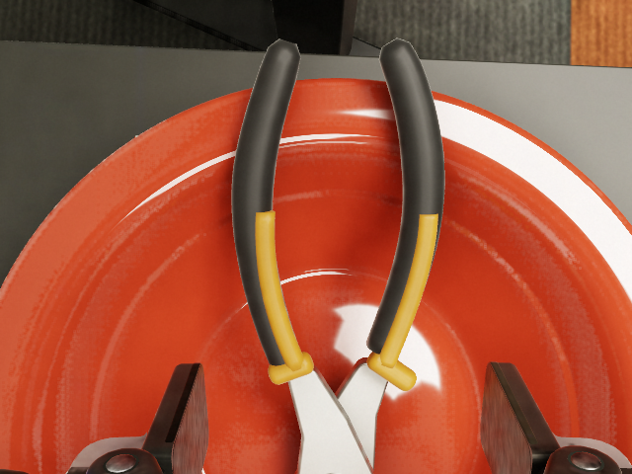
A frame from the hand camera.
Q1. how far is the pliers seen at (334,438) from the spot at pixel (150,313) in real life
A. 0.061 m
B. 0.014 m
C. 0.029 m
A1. A.

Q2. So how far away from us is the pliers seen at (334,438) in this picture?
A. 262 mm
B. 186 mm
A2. B.

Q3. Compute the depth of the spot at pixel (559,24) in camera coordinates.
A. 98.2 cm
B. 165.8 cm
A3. A.

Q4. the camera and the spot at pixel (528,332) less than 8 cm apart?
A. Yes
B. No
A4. B.

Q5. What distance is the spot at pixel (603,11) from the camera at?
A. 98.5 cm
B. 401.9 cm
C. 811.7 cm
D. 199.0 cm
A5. A.

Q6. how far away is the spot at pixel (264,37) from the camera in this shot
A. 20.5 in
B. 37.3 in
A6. B.

